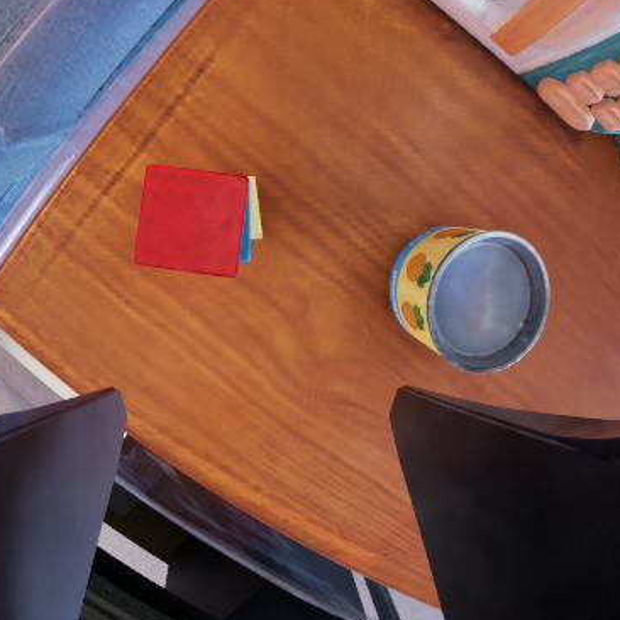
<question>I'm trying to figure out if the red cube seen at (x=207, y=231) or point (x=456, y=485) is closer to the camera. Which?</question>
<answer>The closer one is point (x=456, y=485).</answer>
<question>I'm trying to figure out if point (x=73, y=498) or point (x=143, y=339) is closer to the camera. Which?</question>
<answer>The closer one is point (x=73, y=498).</answer>
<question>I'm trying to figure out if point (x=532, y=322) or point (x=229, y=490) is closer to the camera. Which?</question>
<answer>The closer one is point (x=532, y=322).</answer>
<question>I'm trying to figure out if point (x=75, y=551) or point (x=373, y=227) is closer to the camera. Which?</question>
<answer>The closer one is point (x=75, y=551).</answer>
